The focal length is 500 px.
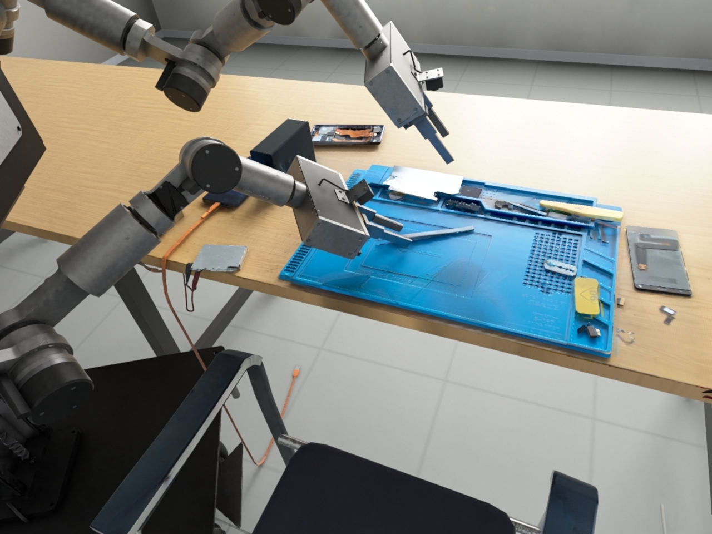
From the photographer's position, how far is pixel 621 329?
0.63 metres

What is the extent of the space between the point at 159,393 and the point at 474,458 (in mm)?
782

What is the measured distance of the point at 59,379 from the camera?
48.9 centimetres

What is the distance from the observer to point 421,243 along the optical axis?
77.2 cm

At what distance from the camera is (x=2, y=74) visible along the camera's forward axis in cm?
62.6

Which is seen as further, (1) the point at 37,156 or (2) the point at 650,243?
(2) the point at 650,243

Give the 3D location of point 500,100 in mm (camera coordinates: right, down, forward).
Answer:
(313, -359, 1088)

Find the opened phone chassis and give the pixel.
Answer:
[343, 135]

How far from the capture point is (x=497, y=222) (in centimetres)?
79.1

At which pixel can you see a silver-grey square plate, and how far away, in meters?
(221, 262), 0.780 meters

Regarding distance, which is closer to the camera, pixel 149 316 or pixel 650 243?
pixel 650 243

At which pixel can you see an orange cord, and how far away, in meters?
(210, 209), 0.882 meters

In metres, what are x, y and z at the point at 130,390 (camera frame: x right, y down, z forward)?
(-0.503, 0.276, 1.122)

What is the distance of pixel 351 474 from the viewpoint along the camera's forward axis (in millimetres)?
815

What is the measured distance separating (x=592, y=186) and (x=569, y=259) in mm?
196

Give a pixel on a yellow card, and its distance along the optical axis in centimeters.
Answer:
(584, 288), 66.8 centimeters

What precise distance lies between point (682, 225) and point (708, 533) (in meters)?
0.80

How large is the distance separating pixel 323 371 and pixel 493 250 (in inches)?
35.28

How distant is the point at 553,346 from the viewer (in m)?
0.62

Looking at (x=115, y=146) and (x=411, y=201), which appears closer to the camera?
(x=411, y=201)

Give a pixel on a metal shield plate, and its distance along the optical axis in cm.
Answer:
(420, 178), 87.7 cm

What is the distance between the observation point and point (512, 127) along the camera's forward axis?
1.00m
